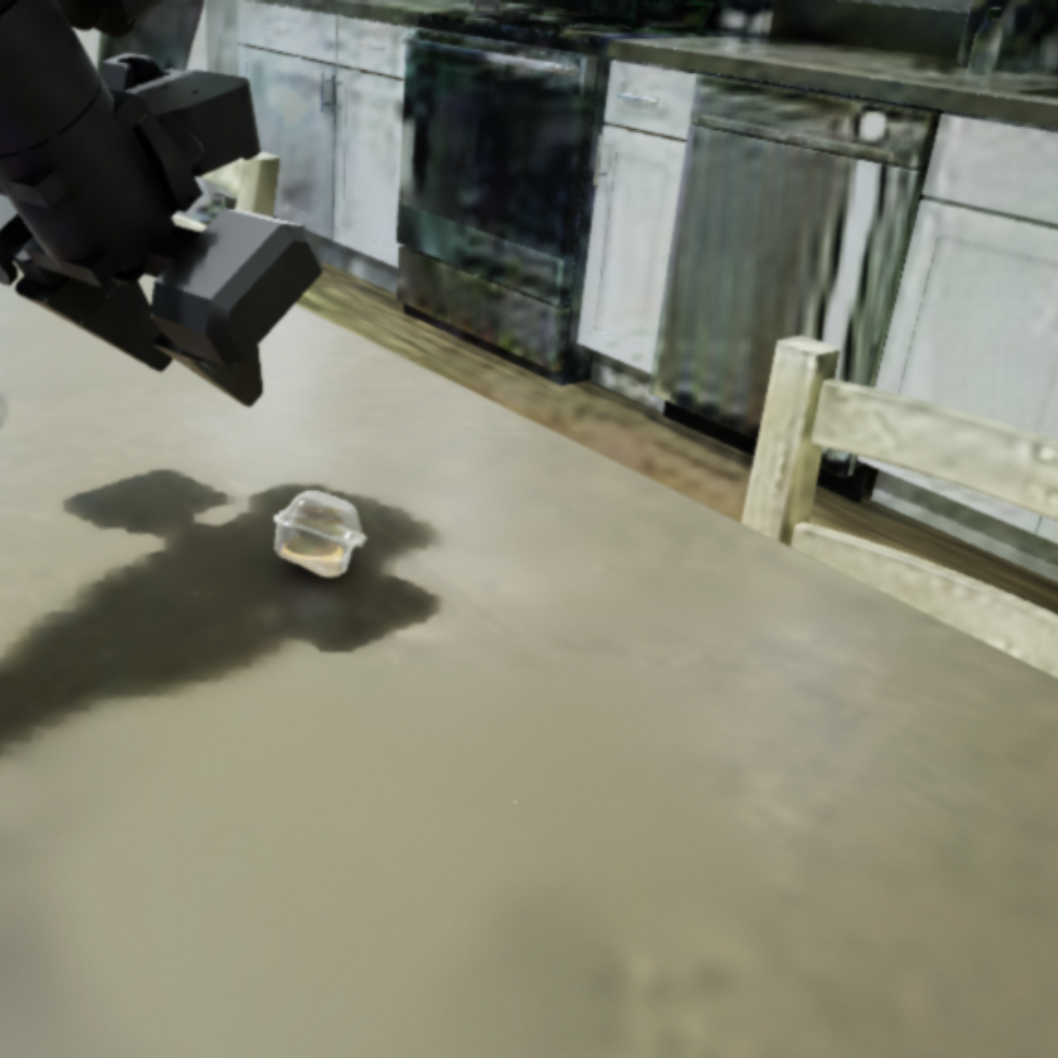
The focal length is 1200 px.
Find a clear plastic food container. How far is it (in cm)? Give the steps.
Position in the image: (315, 546)
Edges: (279, 513), (353, 547)
Size in the image = √((353 - 279)² + (547 - 513)²) = 81 px
Real size ≈ 3.9 cm
Depth = focal length × real size / size in the image = 1200 × 3.9 / 81 = 57.8 cm
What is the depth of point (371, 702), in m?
0.486
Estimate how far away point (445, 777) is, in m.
0.445
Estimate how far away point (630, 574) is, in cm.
59.0
